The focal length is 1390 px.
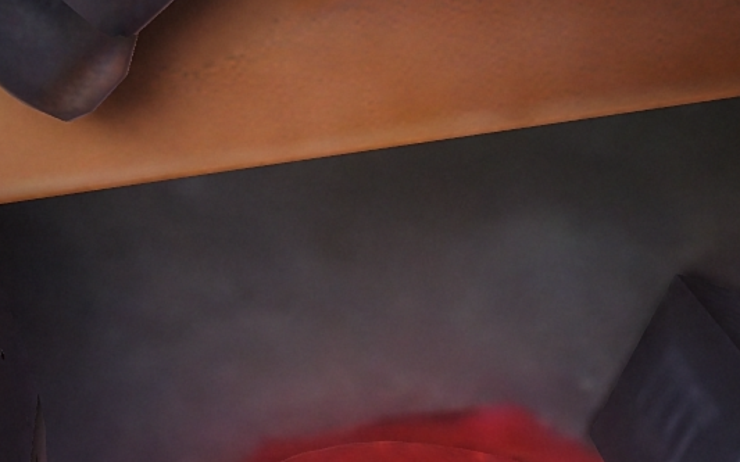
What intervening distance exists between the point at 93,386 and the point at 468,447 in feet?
1.038

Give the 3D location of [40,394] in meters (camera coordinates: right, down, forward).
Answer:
(-0.261, 0.130, 1.081)

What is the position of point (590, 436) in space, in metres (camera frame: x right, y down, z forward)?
(0.184, 0.172, 1.170)

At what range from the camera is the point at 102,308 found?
105.9 centimetres

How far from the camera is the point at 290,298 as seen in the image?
108.1cm

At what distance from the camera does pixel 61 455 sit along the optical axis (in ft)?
3.631

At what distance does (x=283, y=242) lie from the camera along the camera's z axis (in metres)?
1.061

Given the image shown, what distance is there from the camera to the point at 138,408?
110.0cm

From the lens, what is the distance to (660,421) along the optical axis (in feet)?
3.528

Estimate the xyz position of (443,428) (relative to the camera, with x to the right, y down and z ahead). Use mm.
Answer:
(61, 163, 1151)

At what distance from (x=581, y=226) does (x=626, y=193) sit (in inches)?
1.68

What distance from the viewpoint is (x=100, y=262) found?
41.10 inches

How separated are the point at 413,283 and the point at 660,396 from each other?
0.209 m

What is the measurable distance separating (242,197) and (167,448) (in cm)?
22.8

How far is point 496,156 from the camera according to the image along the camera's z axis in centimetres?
105.9

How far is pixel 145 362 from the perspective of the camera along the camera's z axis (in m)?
1.084
